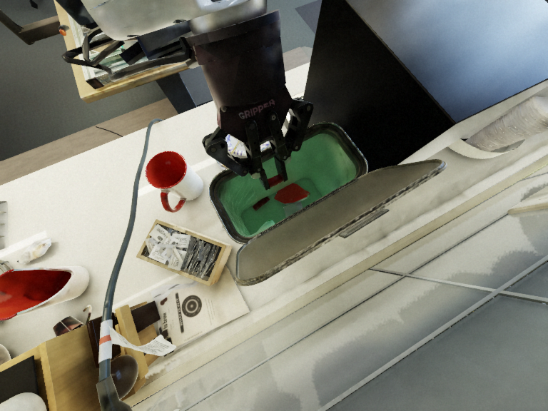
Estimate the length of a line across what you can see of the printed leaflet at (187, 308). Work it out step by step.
Physical size: about 19.6 cm
Edges: (157, 324), (236, 284)
Apparent size = sqrt((236 - 157)^2 + (324 - 284)^2) = 89 px
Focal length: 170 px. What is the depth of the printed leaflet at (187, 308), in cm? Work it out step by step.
Depth = focal length * physical size / apparent size = 170 * 19.6 / 89 = 37.4 cm
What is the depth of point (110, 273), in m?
0.432
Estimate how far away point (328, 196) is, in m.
0.255
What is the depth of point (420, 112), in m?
0.178
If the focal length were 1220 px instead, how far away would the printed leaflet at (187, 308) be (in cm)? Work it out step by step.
Depth = focal length * physical size / apparent size = 1220 * 19.6 / 89 = 268.7 cm
